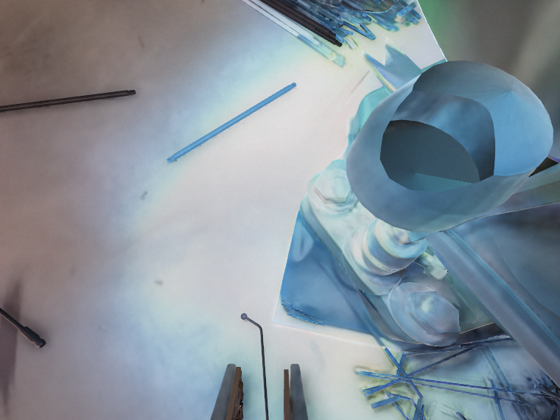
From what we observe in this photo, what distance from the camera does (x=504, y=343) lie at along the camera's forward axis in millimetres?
142

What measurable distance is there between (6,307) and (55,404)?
55 millimetres

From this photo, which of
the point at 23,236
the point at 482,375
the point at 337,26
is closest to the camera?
the point at 482,375

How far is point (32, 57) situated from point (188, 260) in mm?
190

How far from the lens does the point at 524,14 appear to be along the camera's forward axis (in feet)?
0.056

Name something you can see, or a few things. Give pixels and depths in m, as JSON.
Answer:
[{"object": "thin blue rod", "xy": [191, 147], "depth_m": 0.176}, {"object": "long thin black rod", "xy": [33, 339], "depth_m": 0.138}]

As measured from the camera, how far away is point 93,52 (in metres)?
0.206

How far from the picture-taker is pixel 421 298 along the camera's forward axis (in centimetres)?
11.3

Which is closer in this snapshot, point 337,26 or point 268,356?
point 268,356

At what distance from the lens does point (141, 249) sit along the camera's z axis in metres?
0.157

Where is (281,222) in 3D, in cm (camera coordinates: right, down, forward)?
(0.1, 0.7, 16.3)

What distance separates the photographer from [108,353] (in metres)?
0.140

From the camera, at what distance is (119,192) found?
0.169 m

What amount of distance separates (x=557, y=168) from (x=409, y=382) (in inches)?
5.00

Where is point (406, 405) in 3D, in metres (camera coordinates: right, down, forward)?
(0.058, 0.089, 0.133)

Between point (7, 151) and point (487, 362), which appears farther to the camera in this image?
point (7, 151)

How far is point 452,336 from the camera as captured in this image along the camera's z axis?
0.113 m

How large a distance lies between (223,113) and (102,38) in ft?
0.374
